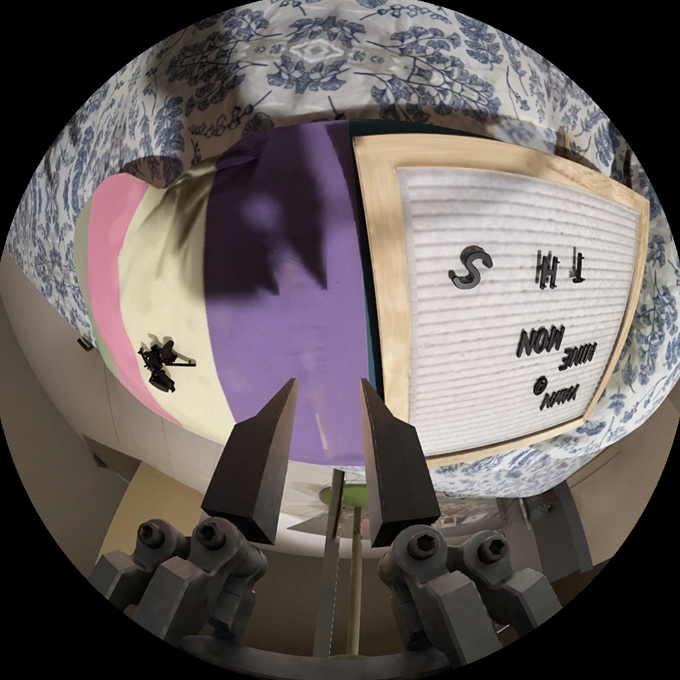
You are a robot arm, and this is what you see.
> What's the depth to pixel [426, 528]?
32 millimetres
> i need the depth for pixel [341, 318]
133 millimetres
> What distance separates pixel [425, 281] from the camera?
105 millimetres
> Which one is deeper in the image, pixel [370, 154] or pixel [254, 159]?
pixel [254, 159]
> How far into the scene is pixel [147, 240], counting from the camera?
114 millimetres
> Say the depth of pixel [193, 360].
141 millimetres
> How far from pixel [147, 240] is pixel [425, 281]?
173 millimetres
